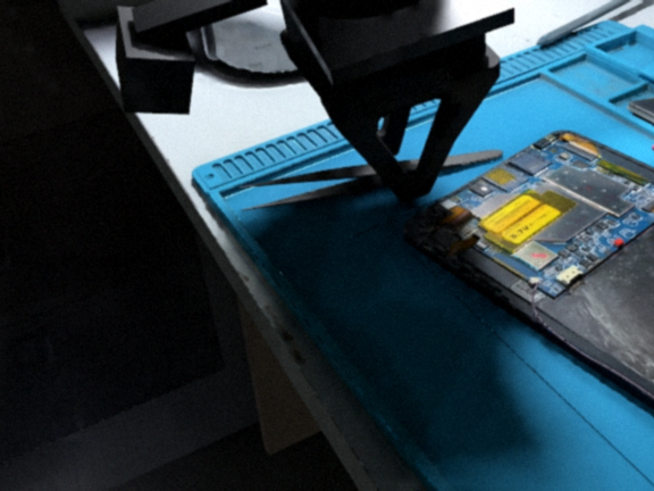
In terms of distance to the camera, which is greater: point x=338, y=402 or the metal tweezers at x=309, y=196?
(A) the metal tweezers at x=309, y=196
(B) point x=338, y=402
A
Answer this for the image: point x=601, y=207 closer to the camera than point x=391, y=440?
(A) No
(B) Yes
A
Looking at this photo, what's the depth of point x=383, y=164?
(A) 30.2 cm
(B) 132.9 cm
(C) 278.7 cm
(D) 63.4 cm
A
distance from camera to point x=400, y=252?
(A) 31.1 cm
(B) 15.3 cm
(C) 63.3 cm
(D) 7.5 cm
A
